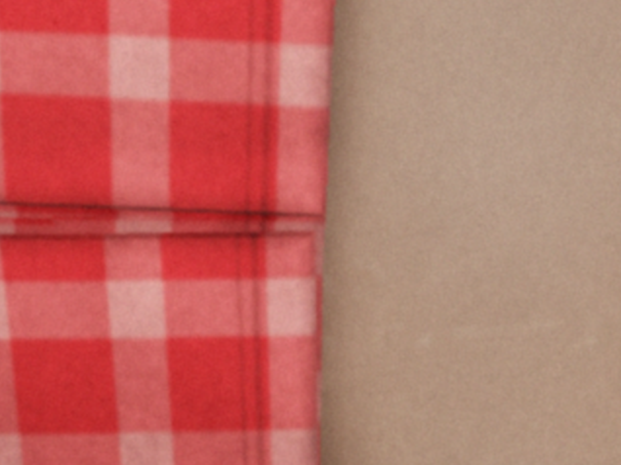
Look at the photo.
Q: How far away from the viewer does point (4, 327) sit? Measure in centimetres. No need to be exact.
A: 21 centimeters
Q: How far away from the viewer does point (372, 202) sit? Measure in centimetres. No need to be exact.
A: 21 centimeters
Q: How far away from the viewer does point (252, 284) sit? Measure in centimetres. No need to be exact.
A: 21 centimeters
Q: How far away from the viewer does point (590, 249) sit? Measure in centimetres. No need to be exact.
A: 22 centimeters
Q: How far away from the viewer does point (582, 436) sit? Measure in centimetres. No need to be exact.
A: 22 centimeters
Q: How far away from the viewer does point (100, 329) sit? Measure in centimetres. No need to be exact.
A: 21 centimeters
